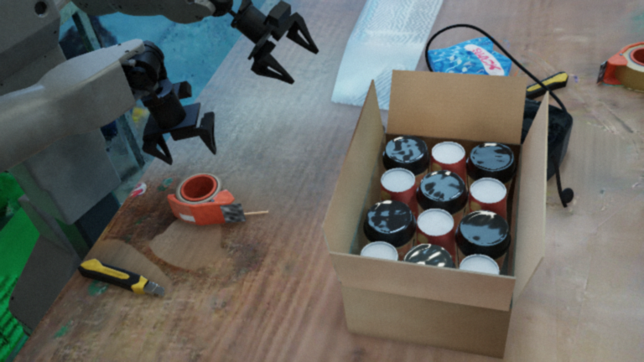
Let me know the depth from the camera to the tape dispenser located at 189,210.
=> approx. 119.4 cm
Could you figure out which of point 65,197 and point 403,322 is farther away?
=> point 65,197
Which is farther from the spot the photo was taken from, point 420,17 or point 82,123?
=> point 420,17
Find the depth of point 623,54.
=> approx. 136.1 cm
